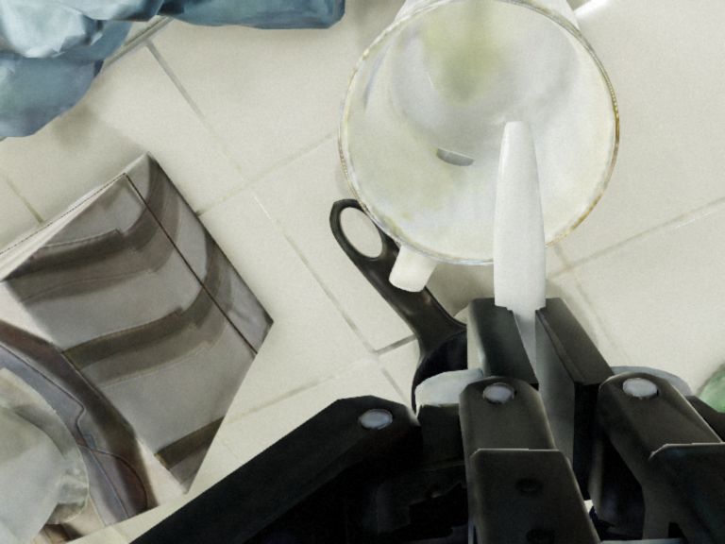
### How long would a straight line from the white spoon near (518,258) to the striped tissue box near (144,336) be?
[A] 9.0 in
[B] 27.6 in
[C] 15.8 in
A

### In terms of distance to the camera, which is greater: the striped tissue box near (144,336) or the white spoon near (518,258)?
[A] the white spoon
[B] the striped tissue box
B

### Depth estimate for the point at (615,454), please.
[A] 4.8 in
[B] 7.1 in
A

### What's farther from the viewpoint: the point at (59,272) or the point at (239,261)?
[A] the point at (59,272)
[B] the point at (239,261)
B

